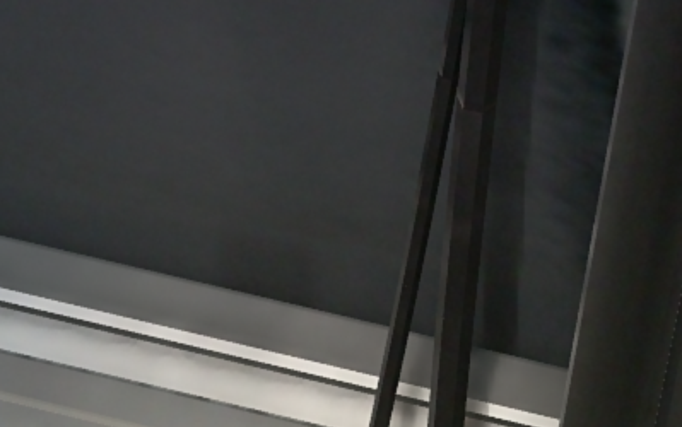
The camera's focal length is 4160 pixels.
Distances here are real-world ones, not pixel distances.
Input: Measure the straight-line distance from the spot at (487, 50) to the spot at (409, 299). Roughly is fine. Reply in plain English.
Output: They're about 2 in apart.
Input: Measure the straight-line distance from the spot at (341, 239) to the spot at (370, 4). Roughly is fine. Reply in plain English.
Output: They're about 2 in apart.
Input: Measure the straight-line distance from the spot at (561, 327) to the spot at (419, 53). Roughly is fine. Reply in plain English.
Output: They're about 2 in apart.
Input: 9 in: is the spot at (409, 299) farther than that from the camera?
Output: yes
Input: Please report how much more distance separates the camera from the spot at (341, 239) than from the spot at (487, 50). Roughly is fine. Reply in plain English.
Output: Looks like 3 in.
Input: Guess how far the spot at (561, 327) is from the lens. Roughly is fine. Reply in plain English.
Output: Roughly 21 in.
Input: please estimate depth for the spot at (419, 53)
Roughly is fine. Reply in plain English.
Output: Around 20 in.
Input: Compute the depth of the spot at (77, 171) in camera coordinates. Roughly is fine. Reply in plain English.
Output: Roughly 21 in from the viewpoint.
